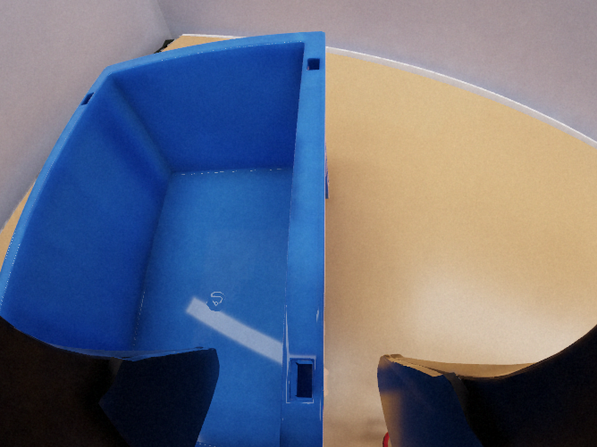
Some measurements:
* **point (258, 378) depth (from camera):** 177 millimetres.
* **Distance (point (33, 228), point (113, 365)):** 120 millimetres.
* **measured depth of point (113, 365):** 50 millimetres.
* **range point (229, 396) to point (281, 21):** 397 millimetres.
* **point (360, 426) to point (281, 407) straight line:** 119 millimetres.
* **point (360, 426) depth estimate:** 159 millimetres.
